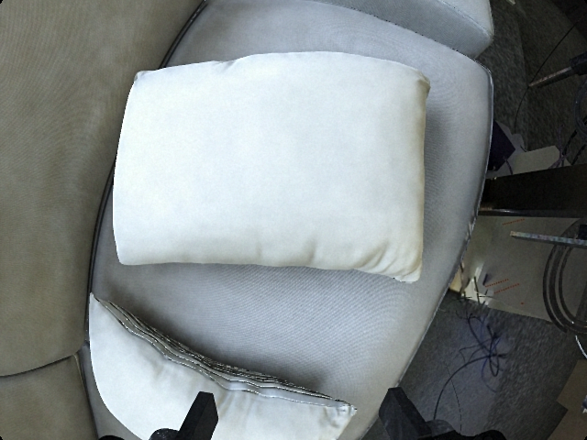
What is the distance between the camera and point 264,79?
21.5 cm

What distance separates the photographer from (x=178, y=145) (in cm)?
22.5

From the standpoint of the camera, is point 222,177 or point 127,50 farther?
point 127,50

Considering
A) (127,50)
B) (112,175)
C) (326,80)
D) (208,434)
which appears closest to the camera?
(208,434)

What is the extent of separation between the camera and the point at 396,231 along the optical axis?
22.8 cm

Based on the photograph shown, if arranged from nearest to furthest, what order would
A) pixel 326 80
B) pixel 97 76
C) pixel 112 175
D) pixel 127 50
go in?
pixel 326 80 → pixel 97 76 → pixel 127 50 → pixel 112 175

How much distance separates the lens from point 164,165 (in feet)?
0.743

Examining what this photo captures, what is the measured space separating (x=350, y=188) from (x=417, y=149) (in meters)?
0.092

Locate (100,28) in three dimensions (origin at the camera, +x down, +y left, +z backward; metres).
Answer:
(-0.267, 0.270, -0.202)

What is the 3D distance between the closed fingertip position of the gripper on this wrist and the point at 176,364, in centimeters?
24.2

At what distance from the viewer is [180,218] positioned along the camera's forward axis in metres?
0.228

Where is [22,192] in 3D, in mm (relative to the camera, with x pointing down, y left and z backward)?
(-36, 365, -194)

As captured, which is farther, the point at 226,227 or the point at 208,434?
the point at 226,227

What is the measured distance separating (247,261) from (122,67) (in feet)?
1.150

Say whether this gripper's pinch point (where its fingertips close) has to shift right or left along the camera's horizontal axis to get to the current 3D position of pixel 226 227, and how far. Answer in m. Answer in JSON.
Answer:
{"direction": "left", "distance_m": 0.065}

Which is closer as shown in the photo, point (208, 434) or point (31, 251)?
point (208, 434)

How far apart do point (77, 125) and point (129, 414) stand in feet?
1.381

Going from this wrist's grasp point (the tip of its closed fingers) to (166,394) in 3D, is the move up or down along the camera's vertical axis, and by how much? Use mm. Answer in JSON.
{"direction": "down", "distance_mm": 125}

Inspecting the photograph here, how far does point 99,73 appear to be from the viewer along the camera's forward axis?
0.791 feet

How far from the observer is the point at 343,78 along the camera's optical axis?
0.699ft

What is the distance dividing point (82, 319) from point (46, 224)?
0.241m

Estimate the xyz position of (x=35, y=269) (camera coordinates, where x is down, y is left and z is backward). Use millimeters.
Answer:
(75, 392, -231)

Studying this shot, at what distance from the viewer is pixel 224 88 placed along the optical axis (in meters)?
0.219

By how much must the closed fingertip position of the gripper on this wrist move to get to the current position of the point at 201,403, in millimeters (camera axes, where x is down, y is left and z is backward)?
(-11, 44, 24)

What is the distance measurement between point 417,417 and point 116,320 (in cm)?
38.1

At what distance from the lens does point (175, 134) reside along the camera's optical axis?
224mm
